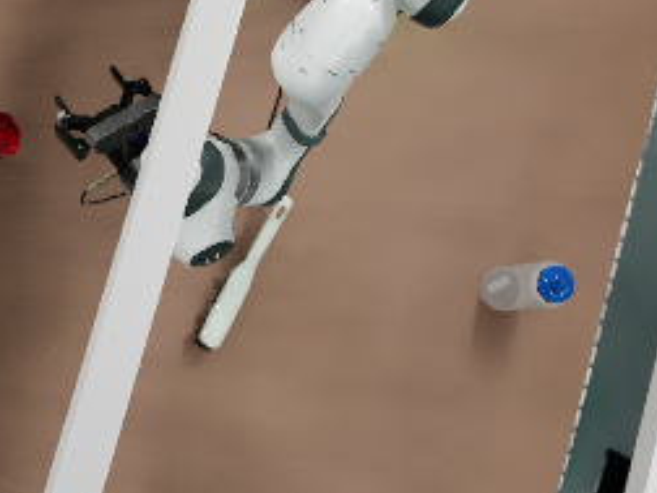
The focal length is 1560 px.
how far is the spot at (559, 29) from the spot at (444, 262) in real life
The real-world distance between the spot at (444, 262) and the spot at (559, 29) is approximately 1.6 feet.
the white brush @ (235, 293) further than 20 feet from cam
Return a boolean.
false
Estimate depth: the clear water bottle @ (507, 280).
Measured from the camera, the clear water bottle @ (507, 280) is 8.6 feet away.
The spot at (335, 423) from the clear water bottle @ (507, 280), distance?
The Euclidean distance from the spot at (335, 423) to the clear water bottle @ (507, 280) measures 1.2 feet.
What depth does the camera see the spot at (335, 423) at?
The range from the camera to the spot at (335, 423) is 8.7 feet.
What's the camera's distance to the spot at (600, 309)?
From the viewpoint of this photo, the spot at (600, 309) is 9.2 feet away.
